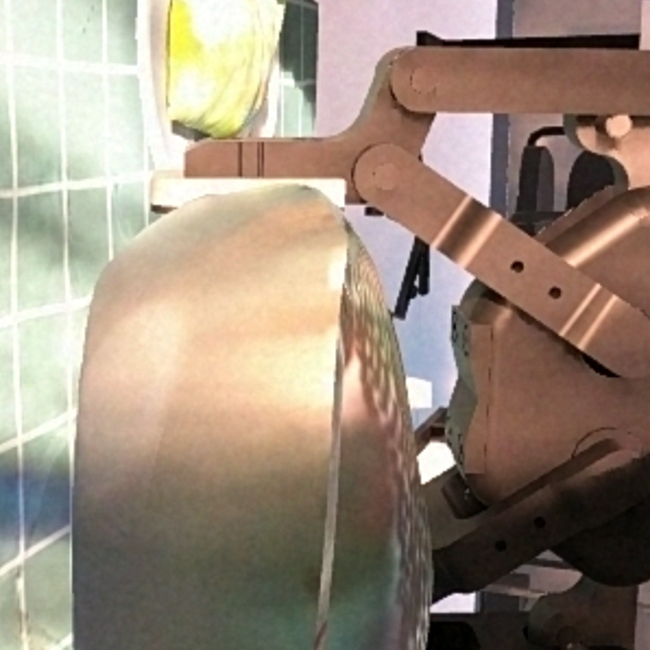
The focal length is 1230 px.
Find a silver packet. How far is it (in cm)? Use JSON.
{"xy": [223, 369], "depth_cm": 12.2}
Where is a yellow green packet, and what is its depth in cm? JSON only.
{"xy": [214, 77], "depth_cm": 57.2}
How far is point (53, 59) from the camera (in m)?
0.471
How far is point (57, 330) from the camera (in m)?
0.488
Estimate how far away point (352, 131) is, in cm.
24.2
